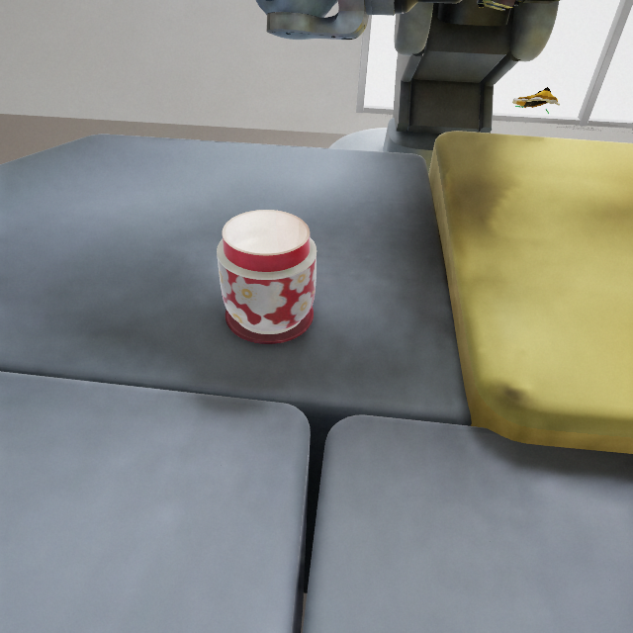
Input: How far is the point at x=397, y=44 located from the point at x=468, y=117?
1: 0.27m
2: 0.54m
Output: 1
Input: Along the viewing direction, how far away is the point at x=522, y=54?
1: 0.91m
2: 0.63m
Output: 1
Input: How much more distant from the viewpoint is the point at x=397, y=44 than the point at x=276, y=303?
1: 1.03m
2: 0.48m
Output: 2
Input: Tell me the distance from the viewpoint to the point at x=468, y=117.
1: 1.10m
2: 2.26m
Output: 1
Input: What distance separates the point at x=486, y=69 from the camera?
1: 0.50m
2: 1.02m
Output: 2
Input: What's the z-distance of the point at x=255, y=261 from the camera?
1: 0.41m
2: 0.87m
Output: 1
